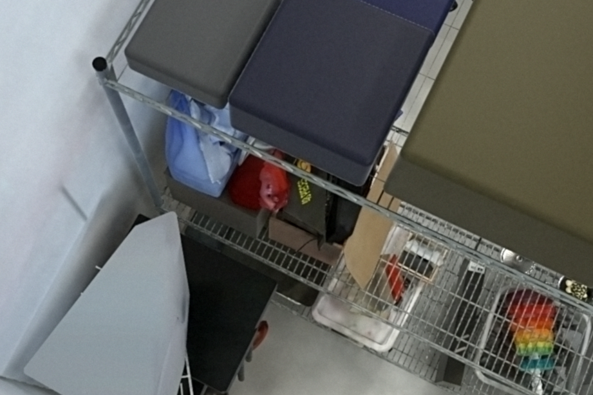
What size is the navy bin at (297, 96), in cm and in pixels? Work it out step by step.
Actual size ≈ 28.6 cm
Opposite edges: (291, 155), (363, 1)
Apparent size = √((363 − 291)² + (155 − 1)²) = 170 px
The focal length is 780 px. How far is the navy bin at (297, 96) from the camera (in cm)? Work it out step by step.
Depth = focal length × actual size ÷ apparent size = 780 × 28.6 ÷ 170 = 131.2 cm
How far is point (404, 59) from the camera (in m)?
1.284
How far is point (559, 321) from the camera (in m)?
2.600
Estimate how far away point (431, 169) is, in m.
1.160
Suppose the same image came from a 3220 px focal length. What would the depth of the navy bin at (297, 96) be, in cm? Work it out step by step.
Depth = focal length × actual size ÷ apparent size = 3220 × 28.6 ÷ 170 = 541.7 cm
